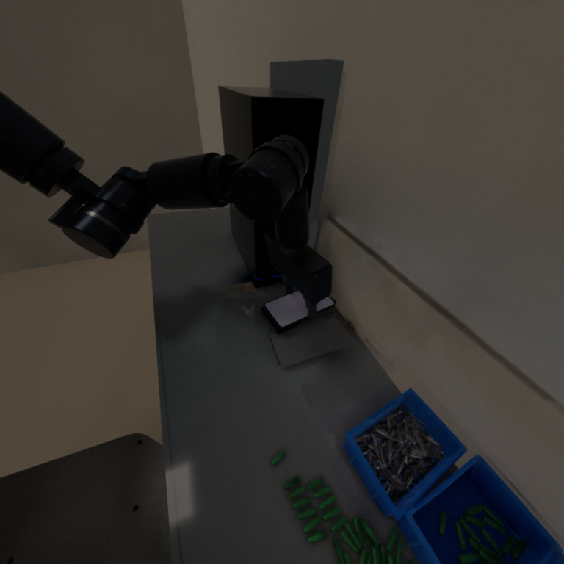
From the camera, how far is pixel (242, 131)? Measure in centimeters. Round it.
45 cm
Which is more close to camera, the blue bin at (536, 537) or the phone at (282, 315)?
the blue bin
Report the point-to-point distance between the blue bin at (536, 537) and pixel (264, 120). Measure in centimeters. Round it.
66 cm
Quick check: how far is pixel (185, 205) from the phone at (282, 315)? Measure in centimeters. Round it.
29 cm
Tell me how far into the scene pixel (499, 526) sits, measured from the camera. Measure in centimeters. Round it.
30 cm
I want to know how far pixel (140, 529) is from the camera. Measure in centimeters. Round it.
53 cm
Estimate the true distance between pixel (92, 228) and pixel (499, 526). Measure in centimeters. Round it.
66 cm
